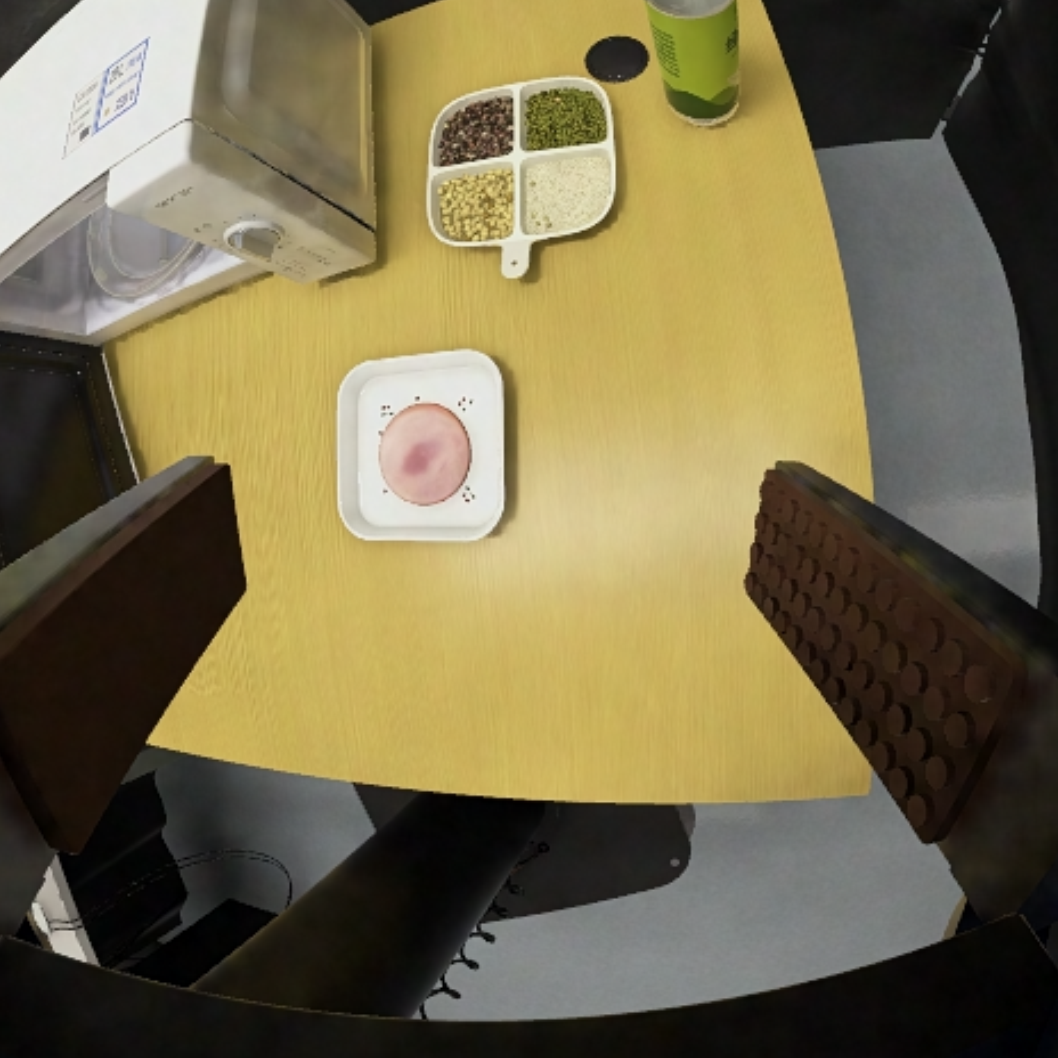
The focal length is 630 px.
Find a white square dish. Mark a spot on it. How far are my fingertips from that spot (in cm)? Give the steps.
Where the fingertips would meet: pixel (494, 499), depth ≈ 10.0 cm
White square dish: pixel (370, 502), depth ≈ 54.1 cm
Forward = object depth − fingertip depth = 54.1 − 10.0 = 44.1 cm
Right of the fingertips ≈ -11.8 cm
Down from the fingertips ≈ -2.0 cm
Straight-line distance = √(forward² + right² + down²) = √(44.1² + (-11.8)² + (-2.0)²) = 45.7 cm
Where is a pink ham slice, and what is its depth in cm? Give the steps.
Position in the image: (422, 464)
Opposite edges: (425, 403), (425, 506)
Size in pixels = 506 − 403 = 103 px
Physical size ≈ 8.5 cm
Distance from the camera = focal length × physical size / size in pixels = 630 × 8.5 / 103 = 52.0 cm
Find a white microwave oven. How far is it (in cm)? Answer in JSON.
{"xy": [279, 153], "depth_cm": 37.7}
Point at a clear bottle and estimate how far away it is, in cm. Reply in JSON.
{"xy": [694, 1], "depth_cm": 28.0}
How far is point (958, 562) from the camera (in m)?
0.053
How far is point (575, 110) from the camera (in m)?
0.454
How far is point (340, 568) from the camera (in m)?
0.560
